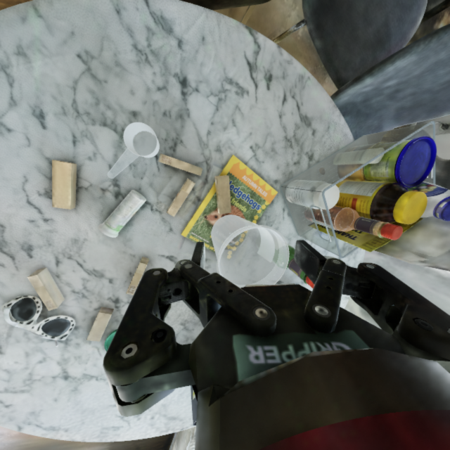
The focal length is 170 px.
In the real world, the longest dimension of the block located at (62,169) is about 7.6 cm.
